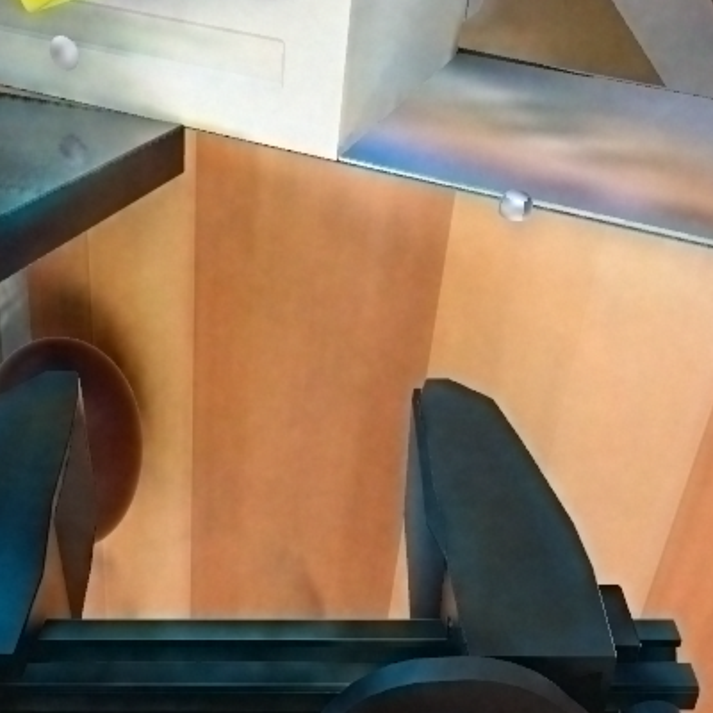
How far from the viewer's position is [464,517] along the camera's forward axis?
11.8 centimetres

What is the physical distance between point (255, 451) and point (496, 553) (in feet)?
0.52

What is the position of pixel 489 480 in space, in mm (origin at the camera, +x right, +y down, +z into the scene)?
(16, 15, 124)

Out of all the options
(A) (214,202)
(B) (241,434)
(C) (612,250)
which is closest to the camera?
(C) (612,250)

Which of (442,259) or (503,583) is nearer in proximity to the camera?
(503,583)

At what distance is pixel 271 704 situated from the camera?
109 mm

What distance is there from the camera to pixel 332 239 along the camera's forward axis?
0.23 m

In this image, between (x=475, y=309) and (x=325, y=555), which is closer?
(x=475, y=309)

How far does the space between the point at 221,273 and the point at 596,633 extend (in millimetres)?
156

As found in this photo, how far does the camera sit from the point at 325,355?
243mm

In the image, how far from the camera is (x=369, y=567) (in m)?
0.27

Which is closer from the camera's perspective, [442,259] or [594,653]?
[594,653]

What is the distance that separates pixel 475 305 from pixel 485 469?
10.0 centimetres

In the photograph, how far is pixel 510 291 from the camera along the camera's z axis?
0.22 metres

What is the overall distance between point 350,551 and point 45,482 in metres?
0.16

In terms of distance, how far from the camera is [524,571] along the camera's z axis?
0.11m

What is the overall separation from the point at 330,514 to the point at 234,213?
0.08 m

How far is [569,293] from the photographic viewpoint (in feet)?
0.70

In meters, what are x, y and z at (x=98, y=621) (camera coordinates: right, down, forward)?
(-0.029, 0.030, 0.115)

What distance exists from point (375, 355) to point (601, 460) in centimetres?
5.5

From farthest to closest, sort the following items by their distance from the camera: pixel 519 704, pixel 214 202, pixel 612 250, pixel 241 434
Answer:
pixel 241 434 → pixel 214 202 → pixel 612 250 → pixel 519 704

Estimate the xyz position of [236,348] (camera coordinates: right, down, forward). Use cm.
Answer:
(-2.9, -0.2, 25.2)

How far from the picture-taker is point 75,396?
0.449 feet
